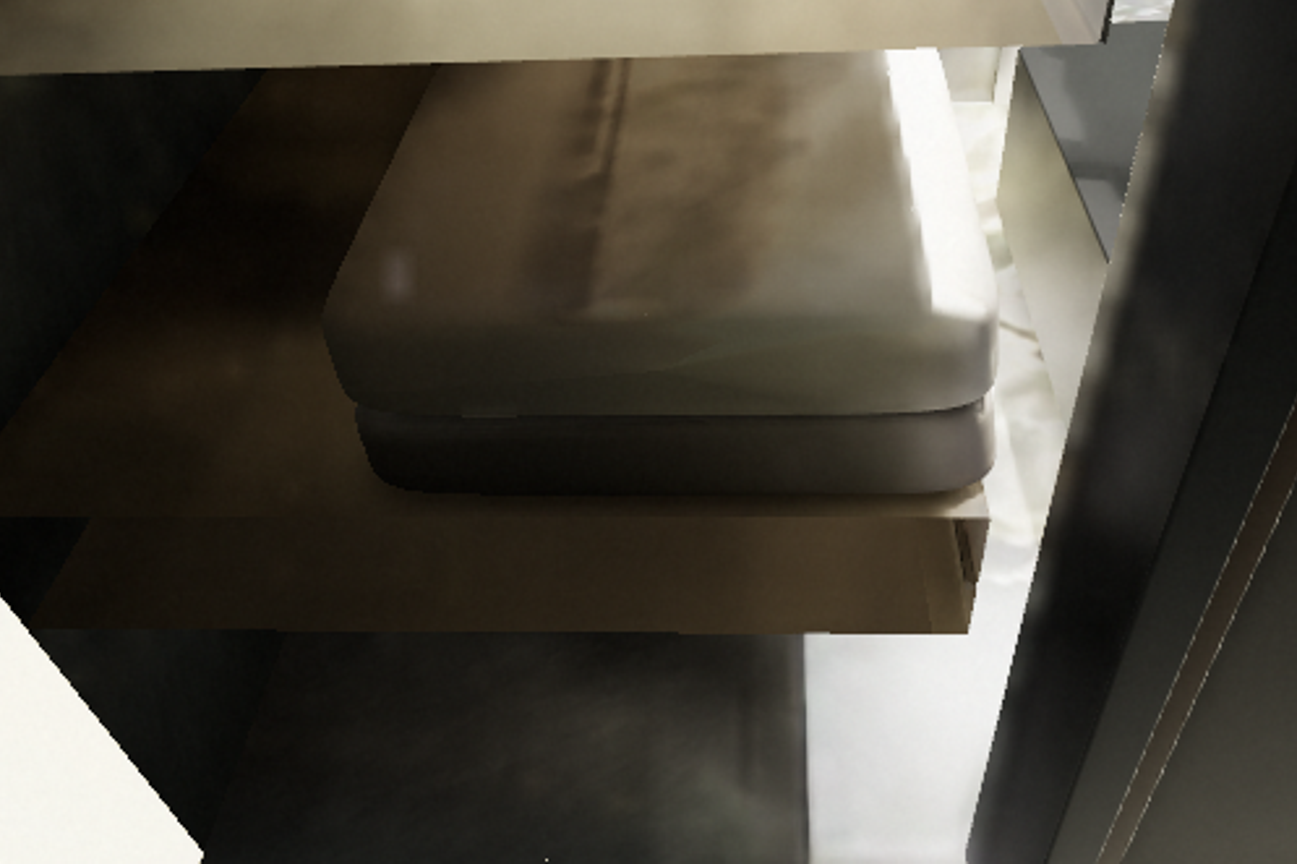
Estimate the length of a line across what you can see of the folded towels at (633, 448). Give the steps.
Actual size: about 31.2 cm
Edge pixels: (368, 455), (996, 440)
Size in the image = sqrt((996 - 368)^2 + (455 - 440)^2) = 628 px
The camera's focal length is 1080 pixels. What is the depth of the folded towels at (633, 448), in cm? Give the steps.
Distance = focal length * actual size / size in the image = 1080 * 31.2 / 628 = 53.7 cm
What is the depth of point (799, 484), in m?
0.543
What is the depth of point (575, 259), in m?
0.506
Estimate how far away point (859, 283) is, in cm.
48.1
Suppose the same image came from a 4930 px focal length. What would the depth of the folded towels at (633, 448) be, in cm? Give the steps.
Distance = focal length * actual size / size in the image = 4930 * 31.2 / 628 = 244.9 cm
